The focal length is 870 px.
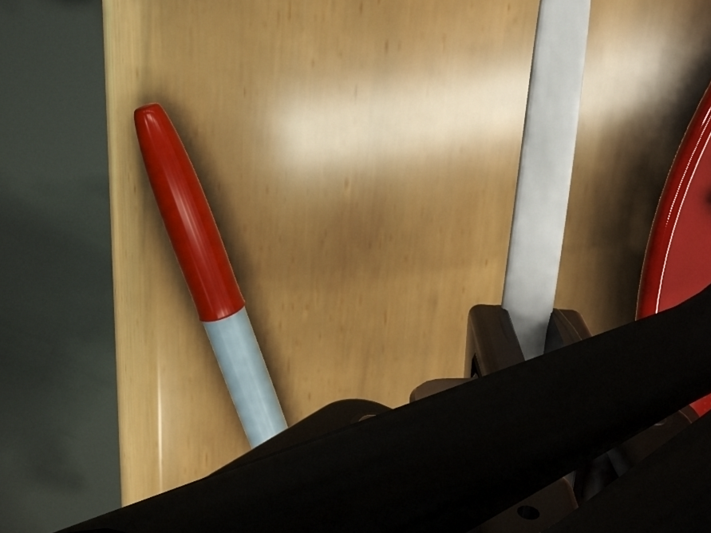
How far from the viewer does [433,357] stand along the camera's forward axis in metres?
0.23

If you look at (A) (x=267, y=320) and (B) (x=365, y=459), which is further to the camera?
(A) (x=267, y=320)

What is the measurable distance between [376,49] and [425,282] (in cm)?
6.0

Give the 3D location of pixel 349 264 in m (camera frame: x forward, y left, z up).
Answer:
(0.221, 0.002, 0.001)

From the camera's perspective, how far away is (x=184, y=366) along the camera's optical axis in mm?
232

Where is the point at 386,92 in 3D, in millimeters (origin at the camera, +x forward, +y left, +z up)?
(205, -7, 41)

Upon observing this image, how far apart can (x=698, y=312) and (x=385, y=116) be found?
18.2 cm

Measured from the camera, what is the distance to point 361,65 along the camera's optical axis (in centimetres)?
20.3

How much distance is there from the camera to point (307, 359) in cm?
23.1

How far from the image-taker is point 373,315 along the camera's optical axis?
0.23m

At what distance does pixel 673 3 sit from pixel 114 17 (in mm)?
129

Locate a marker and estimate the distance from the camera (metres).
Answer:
[245, 387], 0.221 metres

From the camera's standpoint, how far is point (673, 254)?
0.19 meters

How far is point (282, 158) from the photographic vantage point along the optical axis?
0.21 metres

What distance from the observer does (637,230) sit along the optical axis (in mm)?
216

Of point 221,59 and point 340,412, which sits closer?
point 340,412

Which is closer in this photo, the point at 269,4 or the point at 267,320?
the point at 269,4
